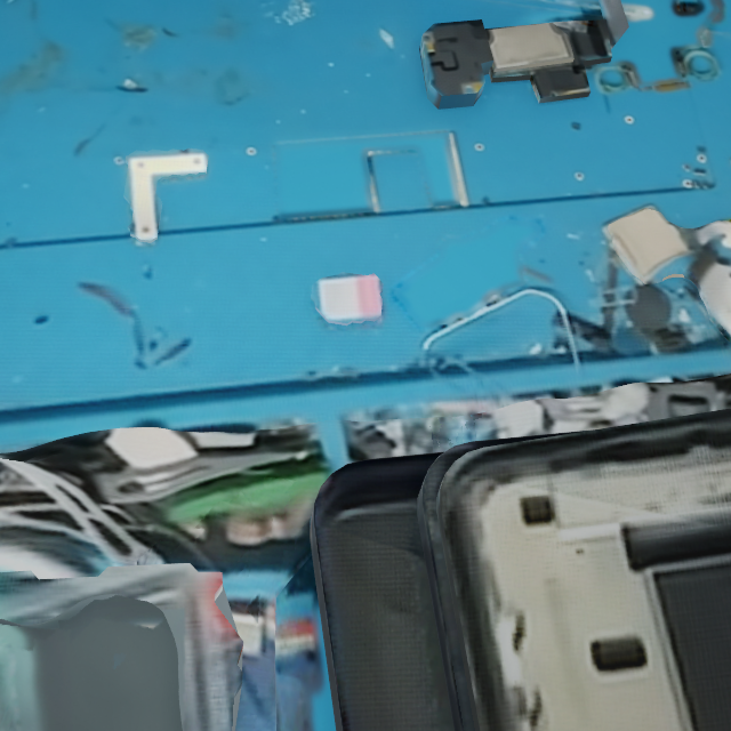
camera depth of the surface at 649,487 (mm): 244
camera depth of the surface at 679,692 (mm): 231
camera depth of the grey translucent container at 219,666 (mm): 254
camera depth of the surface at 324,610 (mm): 250
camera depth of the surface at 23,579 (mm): 256
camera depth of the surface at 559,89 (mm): 323
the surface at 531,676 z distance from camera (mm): 231
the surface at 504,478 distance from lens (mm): 244
